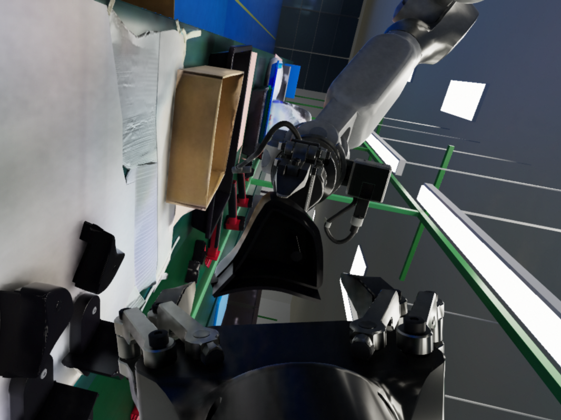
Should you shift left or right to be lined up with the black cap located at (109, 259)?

Left

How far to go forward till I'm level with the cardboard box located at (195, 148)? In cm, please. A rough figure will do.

Approx. 40 cm

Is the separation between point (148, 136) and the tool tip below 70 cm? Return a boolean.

True

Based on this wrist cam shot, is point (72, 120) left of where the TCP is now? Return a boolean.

True

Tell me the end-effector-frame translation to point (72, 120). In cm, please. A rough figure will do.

Left: 16 cm, up: 11 cm and forward: 11 cm

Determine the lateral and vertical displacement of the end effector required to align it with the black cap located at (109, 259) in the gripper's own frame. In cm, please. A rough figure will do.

Left: 15 cm and down: 3 cm

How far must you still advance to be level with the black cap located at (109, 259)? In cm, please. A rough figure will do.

Approx. 15 cm

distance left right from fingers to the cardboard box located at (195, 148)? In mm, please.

Left: 94 mm

